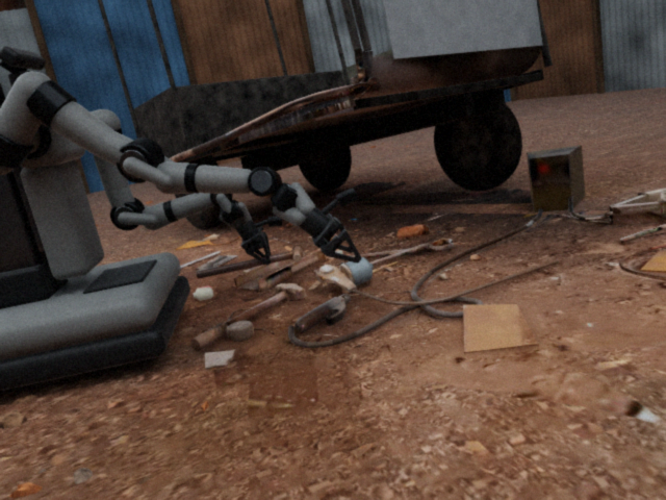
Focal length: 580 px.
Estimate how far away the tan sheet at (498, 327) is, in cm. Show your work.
Real size: about 13.4 cm
Edges: (464, 329), (528, 326)
Size in pixels = sqrt((528 - 464)^2 + (329 - 326)^2) = 64 px
Depth = focal length * real size / size in pixels = 580 * 13.4 / 64 = 121.4 cm
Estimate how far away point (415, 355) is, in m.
1.223
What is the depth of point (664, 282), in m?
1.344
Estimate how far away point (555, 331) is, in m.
1.211
